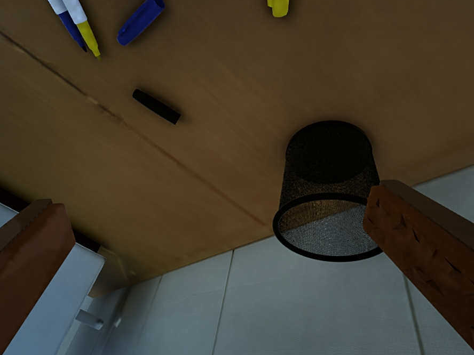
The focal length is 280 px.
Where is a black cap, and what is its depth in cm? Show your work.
Pixel: (153, 103)
Edges: (133, 92), (178, 119)
Size in pixels = sqrt((178 - 133)**2 + (119 - 92)**2) = 52 px
Real size ~ 5.3 cm
Depth = focal length * real size / size in pixels = 280 * 5.3 / 52 = 28.5 cm
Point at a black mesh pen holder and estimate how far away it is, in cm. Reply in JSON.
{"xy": [341, 147], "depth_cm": 23.1}
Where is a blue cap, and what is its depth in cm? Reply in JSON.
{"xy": [150, 13], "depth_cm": 21.9}
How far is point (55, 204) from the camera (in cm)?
6.5
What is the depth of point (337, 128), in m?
0.250
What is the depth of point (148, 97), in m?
0.285
